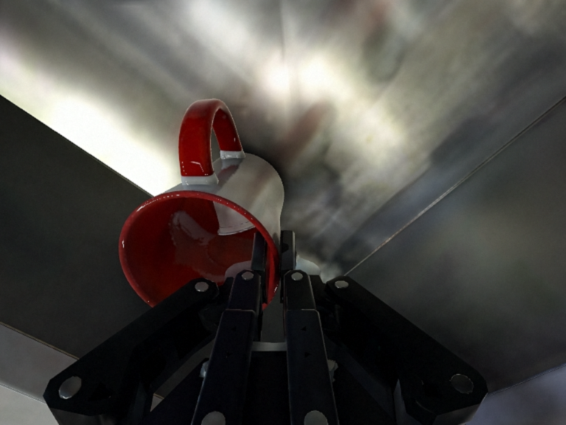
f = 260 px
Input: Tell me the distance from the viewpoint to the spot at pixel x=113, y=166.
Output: That's 24.7 centimeters.
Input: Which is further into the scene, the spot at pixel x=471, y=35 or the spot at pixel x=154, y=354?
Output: I think the spot at pixel x=471, y=35.
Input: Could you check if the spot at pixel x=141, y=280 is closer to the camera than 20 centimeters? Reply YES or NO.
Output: YES
